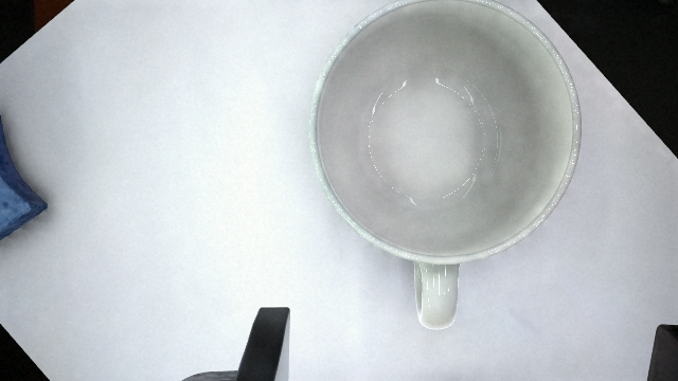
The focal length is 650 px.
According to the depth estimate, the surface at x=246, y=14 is 37.6 centimeters from the camera.
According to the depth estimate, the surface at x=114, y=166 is 37.9 centimeters from the camera.
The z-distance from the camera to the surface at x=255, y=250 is 37.7 centimeters.
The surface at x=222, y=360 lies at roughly 37.8 centimeters from the camera.
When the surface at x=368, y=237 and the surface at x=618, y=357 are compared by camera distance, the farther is the surface at x=618, y=357.
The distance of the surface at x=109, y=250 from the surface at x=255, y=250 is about 8.6 centimeters.
